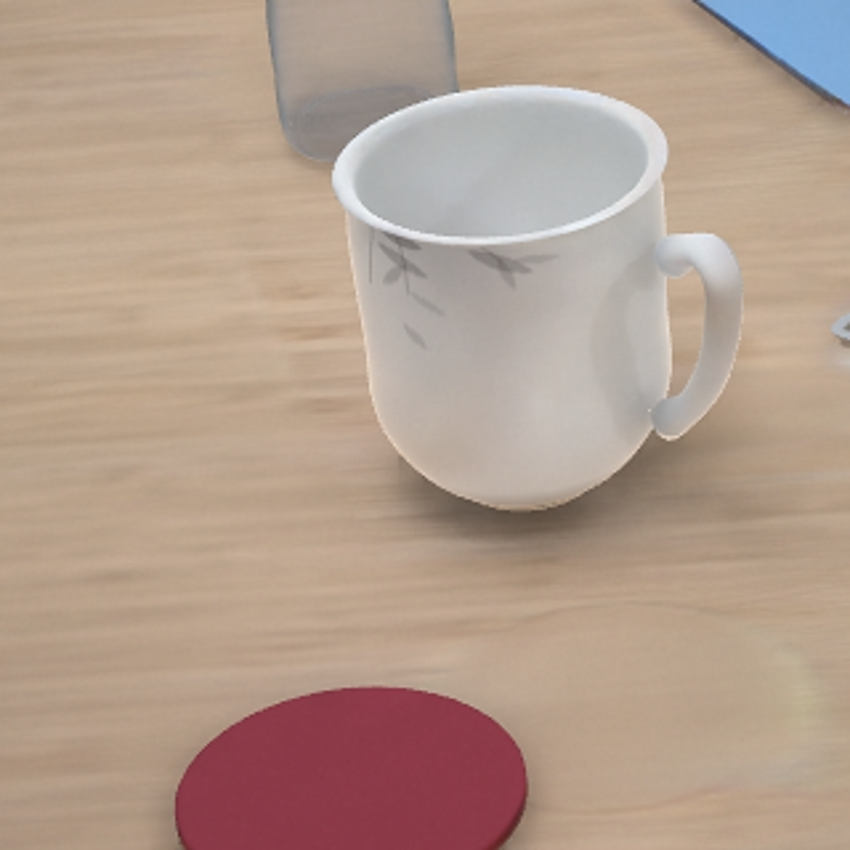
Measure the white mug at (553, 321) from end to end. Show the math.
Actual span ≈ 11.9 cm
Edges: (511, 88), (585, 491)
Apparent span = sqrt((585 - 511)^2 + (491 - 88)^2) = 410 px
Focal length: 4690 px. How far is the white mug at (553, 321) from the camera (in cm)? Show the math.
Depth = focal length * actual span / apparent span = 4690 * 11.9 / 410 = 136.1 cm
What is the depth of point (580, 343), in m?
1.300
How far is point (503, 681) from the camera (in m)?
1.280
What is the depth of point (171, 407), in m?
1.416
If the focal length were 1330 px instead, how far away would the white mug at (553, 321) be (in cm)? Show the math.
Depth = focal length * actual span / apparent span = 1330 * 11.9 / 410 = 38.6 cm
